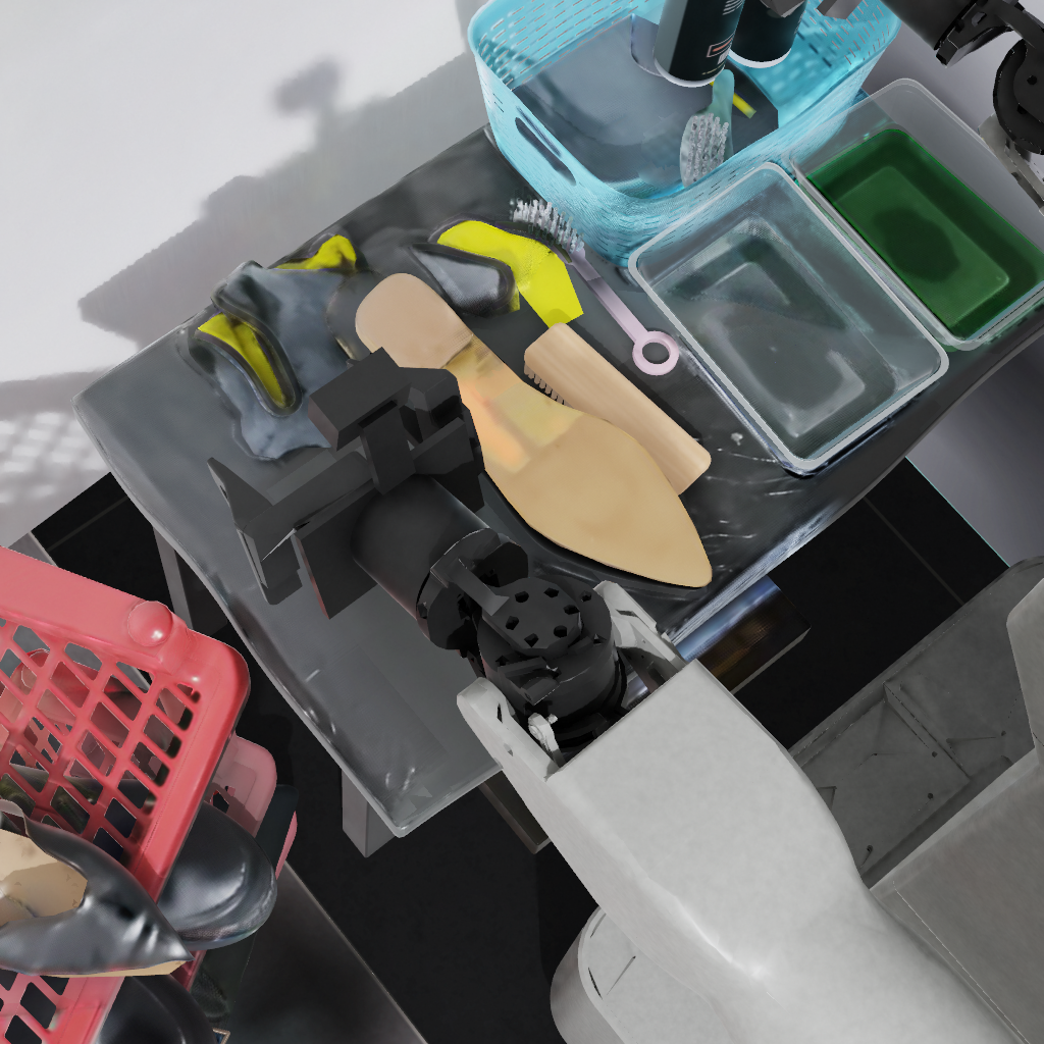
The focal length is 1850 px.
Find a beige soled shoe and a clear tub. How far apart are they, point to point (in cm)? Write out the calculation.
Beige soled shoe: at (609, 483), depth: about 113.5 cm
Clear tub: at (752, 286), depth: about 124.0 cm
Difference in the image plane: about 16.8 cm
Depth difference = 124.0 - 113.5 = 10.5 cm
Distance = sqrt(difference in the image plane^2 + depth difference^2) = sqrt(16.8^2 + 10.5^2) = 19.8 cm
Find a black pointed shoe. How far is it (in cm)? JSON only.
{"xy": [79, 910], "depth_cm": 101.1}
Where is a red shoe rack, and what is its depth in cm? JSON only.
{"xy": [183, 732], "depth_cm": 110.3}
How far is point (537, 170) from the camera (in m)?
1.233
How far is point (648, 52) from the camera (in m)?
1.297
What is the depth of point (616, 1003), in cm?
123.7
